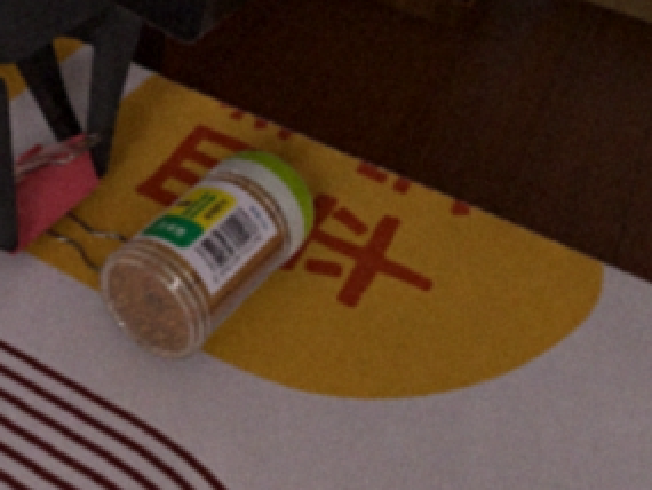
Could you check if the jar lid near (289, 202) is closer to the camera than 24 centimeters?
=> No
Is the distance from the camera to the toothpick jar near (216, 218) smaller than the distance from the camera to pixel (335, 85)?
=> Yes
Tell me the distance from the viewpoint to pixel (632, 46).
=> 208.2 centimeters
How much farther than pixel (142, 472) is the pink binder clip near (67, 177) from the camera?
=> 5.8 centimeters
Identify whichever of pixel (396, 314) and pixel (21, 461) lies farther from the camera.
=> Pixel (396, 314)
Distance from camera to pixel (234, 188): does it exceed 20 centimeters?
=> Yes
